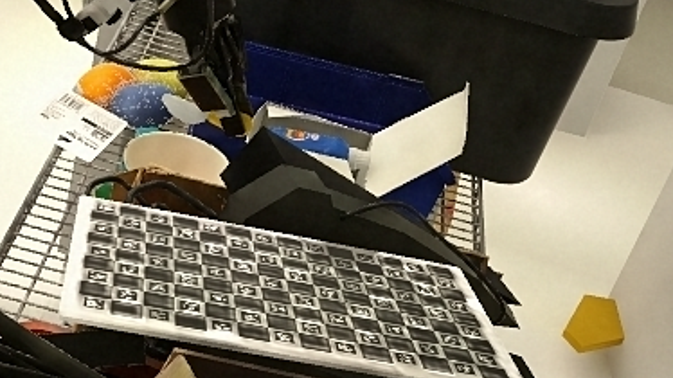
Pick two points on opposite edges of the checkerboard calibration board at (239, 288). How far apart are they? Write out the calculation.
Real size ≈ 29.5 cm
Edge pixels: (68, 257), (498, 335)
Size in pixels = √((498 - 68)² + (335 - 257)²) = 437 px
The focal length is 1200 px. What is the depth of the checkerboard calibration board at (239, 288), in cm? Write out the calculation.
Distance from the camera = focal length · real size / size in pixels = 1200 · 29.5 / 437 = 81.0 cm
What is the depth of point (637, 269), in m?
2.541
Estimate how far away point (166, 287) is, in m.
0.768
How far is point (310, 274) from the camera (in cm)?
84.6
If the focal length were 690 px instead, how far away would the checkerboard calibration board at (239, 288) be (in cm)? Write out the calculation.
Distance from the camera = focal length · real size / size in pixels = 690 · 29.5 / 437 = 46.6 cm
